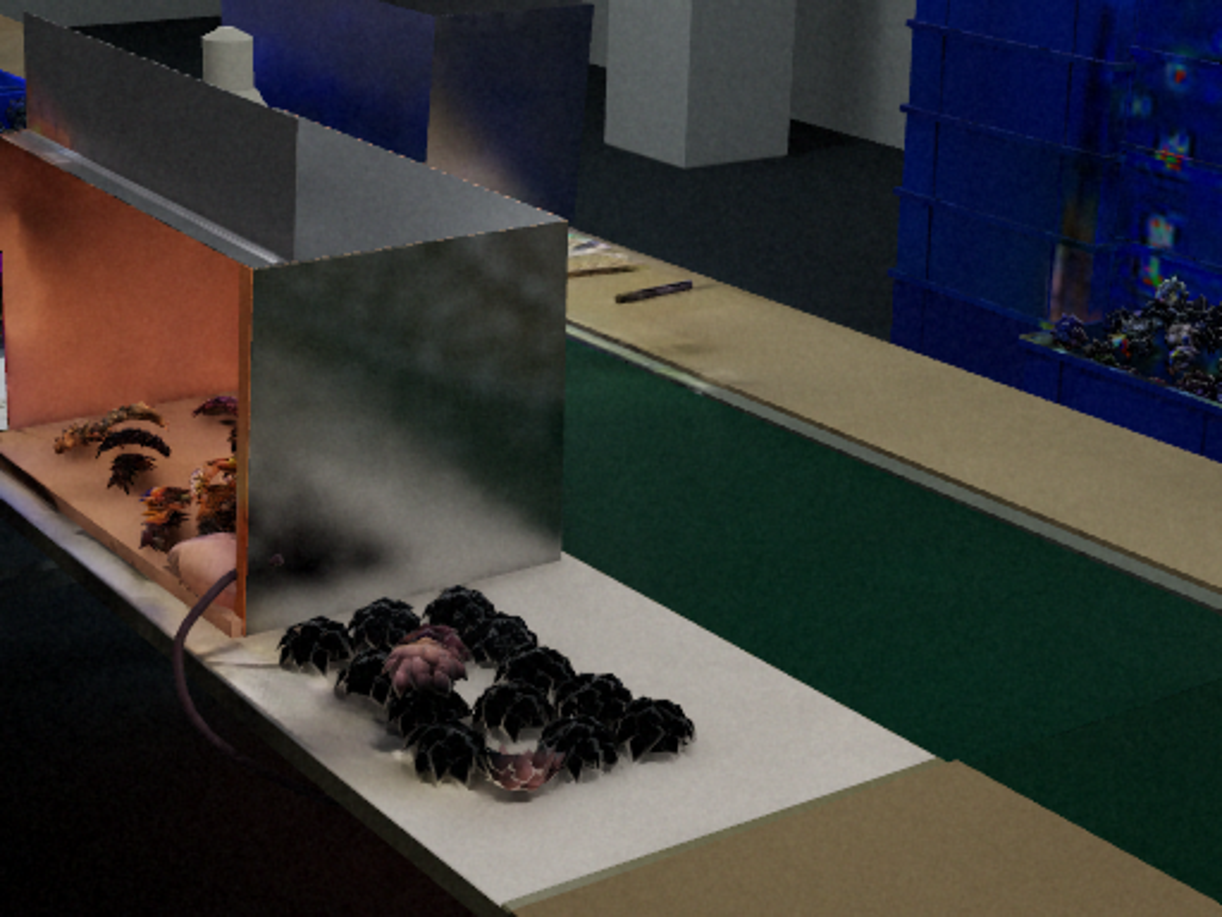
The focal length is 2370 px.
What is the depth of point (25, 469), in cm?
217.7
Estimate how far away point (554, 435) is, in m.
2.004
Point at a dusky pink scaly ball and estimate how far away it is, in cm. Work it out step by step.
Pixel: (418, 672)
Edge pixels: (382, 670), (465, 665)
Size in the image = √((465 − 382)² + (670 − 665)²) = 83 px
True size ≈ 6.1 cm
Distance = focal length × true size / size in the image = 2370 × 6.1 / 83 = 174.2 cm
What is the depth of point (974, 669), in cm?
187.9
